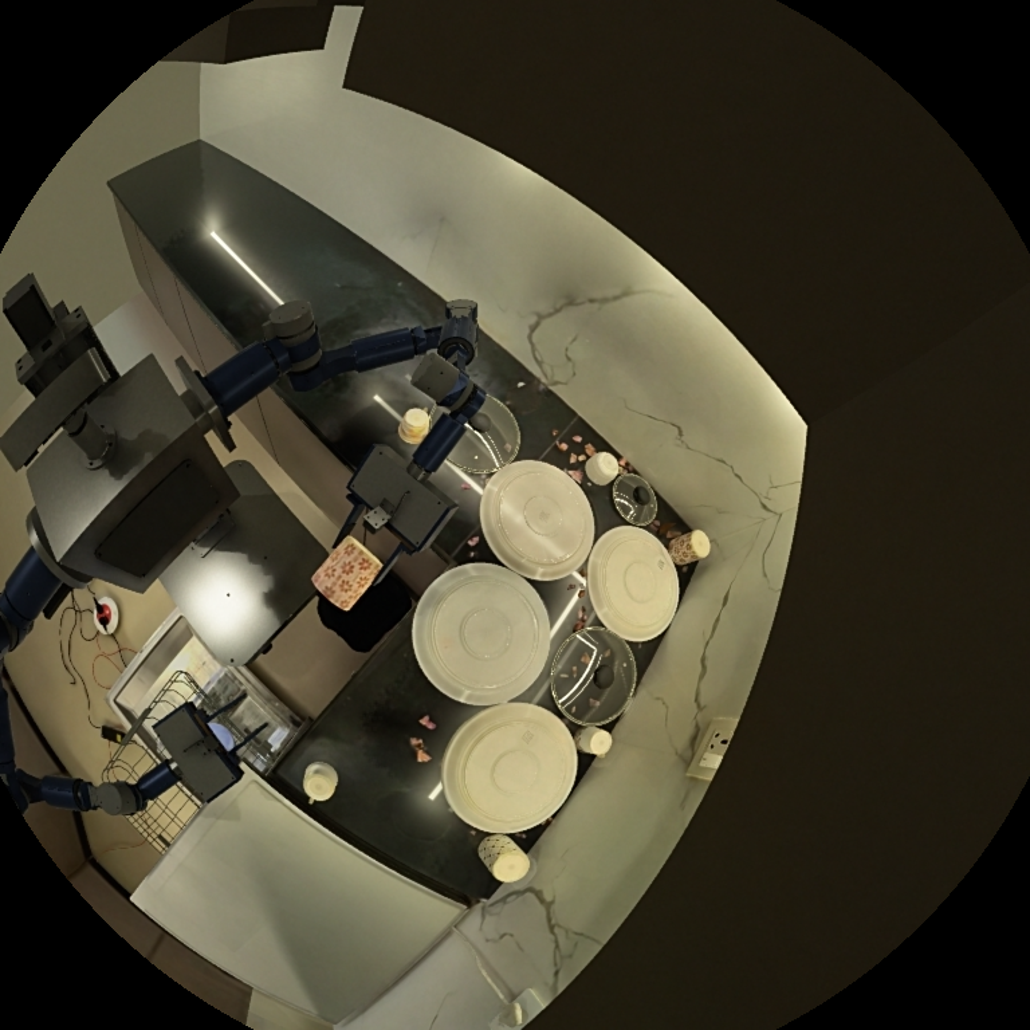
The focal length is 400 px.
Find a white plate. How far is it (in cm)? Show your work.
Location: (487, 624)
Edge pixels: (480, 563), (480, 705)
Apparent span = 705 - 563 = 142 px
Physical span ≈ 30.4 cm
Distance = focal length × physical span / apparent span = 400 × 30.4 / 142 = 85.6 cm
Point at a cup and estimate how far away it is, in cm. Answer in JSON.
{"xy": [337, 577], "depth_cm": 55.8}
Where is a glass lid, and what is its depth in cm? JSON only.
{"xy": [609, 663], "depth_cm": 86.5}
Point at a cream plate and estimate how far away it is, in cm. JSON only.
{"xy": [518, 767], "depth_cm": 71.8}
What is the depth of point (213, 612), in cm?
97.2
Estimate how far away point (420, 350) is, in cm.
69.5
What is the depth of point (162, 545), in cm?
47.2
